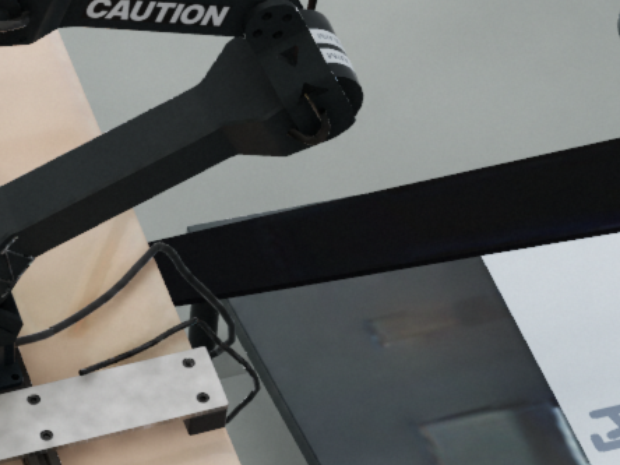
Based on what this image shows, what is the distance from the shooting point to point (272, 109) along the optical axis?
5.514 feet

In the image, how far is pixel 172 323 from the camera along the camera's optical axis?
1881 mm

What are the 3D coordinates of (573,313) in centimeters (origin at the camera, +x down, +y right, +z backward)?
(7.8, 25.4, -268.4)

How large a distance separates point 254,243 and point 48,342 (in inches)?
21.35

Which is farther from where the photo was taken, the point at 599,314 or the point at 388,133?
the point at 388,133

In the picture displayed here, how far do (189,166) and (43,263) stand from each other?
0.742 ft

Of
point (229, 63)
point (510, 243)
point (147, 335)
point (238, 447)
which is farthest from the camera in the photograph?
point (238, 447)

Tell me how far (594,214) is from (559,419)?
0.832 feet

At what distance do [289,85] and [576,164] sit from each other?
85.2cm

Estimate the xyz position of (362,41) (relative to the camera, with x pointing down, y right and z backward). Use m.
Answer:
(-0.220, 0.060, -3.184)

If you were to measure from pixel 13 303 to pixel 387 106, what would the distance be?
1413mm

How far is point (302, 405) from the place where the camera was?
8.496ft

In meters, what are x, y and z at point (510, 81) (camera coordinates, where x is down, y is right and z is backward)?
(-0.172, 0.229, -3.165)

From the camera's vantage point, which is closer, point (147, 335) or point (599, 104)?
point (147, 335)

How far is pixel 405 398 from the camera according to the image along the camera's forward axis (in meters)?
2.60

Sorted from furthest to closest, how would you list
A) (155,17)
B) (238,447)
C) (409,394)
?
(238,447), (409,394), (155,17)

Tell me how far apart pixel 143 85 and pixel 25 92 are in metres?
1.11

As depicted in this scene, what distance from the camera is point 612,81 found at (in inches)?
125.20

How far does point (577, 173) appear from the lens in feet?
8.10

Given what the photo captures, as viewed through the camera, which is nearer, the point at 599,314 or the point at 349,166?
the point at 599,314

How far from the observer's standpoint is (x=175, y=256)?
1.95 metres

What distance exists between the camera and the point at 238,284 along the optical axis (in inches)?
92.73

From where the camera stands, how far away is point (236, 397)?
284.2 cm
